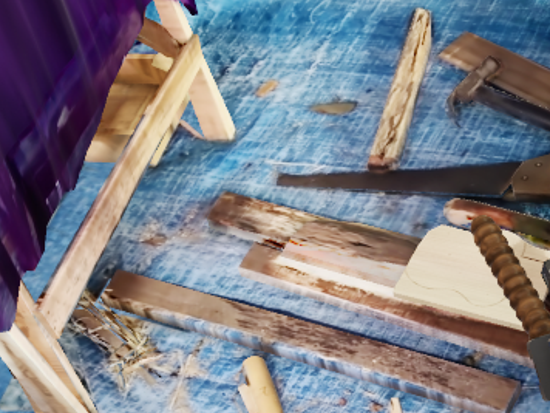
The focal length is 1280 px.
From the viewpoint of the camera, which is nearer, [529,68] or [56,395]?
[56,395]

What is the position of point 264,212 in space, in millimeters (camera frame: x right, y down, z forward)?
(-14, 9, 1854)

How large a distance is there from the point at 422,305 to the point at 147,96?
2.249 feet

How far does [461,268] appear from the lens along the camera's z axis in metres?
1.640

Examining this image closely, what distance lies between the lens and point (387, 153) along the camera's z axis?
188.2 cm

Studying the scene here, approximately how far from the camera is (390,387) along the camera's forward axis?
1.606 metres

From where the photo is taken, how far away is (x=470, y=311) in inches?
62.51

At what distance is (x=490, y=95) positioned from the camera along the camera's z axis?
75.42 inches

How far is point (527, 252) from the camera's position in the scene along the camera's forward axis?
164.2 cm

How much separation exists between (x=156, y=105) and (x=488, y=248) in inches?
20.83

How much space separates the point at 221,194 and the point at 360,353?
0.388 m

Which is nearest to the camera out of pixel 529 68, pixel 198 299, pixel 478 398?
pixel 478 398

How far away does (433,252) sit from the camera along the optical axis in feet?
5.468

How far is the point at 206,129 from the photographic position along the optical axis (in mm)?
2010

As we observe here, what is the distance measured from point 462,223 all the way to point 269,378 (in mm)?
350

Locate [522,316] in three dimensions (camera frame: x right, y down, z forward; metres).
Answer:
(0.277, 0.123, 1.426)

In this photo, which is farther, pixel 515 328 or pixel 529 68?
pixel 529 68
